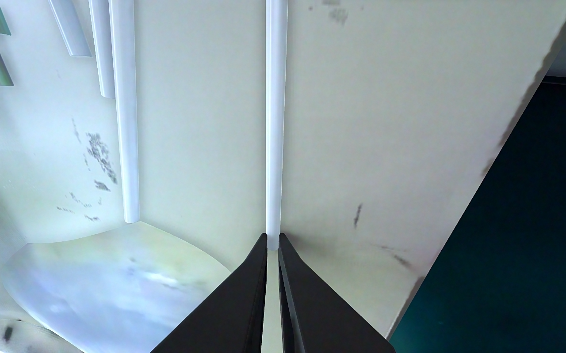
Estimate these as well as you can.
(1) How much distance separates the camera from the thin white rod at (x=124, y=57)? Tell me briefly.
Solution: Around 8.2 cm.
(2) distance camera the point at (x=5, y=84)
Tell me briefly.
Solution: 9.9 cm from the camera.
(3) Give me the range from the camera to the point at (x=76, y=56). Answer in a sentence.
Solution: The camera is 8.6 cm from the point at (x=76, y=56).
(4) The point at (x=120, y=63): less than 14 cm from camera? (Y/N)
Solution: Y
(5) I'm wondering how far the thin white rod at (x=124, y=57) is from the point at (x=5, y=84). Tell me briefly.
Solution: Roughly 7.8 cm in a straight line.
